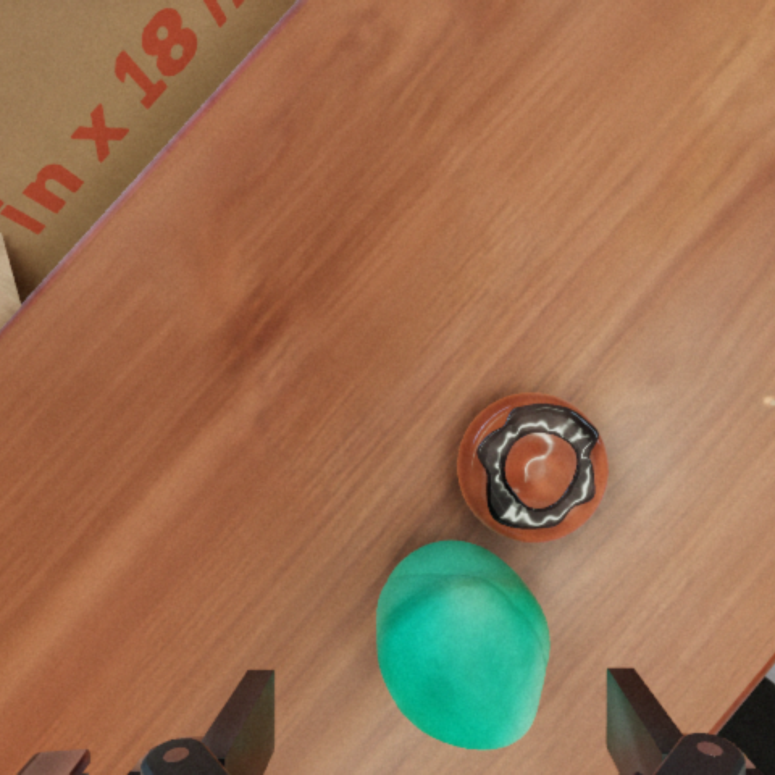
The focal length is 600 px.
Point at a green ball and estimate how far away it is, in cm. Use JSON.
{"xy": [454, 653], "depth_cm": 19.5}
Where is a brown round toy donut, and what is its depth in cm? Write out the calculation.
Pixel: (504, 473)
Endpoints: (479, 414), (586, 521)
Size in pixels = sqrt((586 - 479)**2 + (521 - 414)**2) = 151 px
Real size ~ 5.9 cm
Distance = focal length * real size / size in pixels = 600 * 5.9 / 151 = 23.4 cm
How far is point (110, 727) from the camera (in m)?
0.25
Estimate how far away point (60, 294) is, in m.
0.26
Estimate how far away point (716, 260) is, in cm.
26.2
